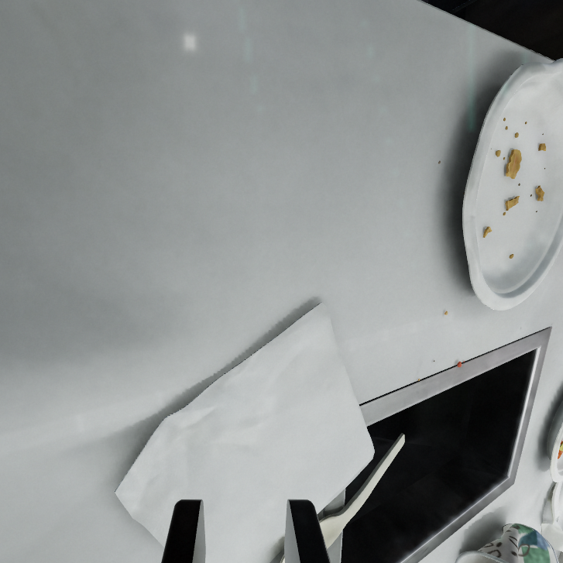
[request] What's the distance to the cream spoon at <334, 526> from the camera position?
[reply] 187 mm
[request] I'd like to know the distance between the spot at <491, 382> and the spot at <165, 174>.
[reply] 402 mm
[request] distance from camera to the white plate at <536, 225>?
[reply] 275 mm
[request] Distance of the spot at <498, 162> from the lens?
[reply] 231 mm
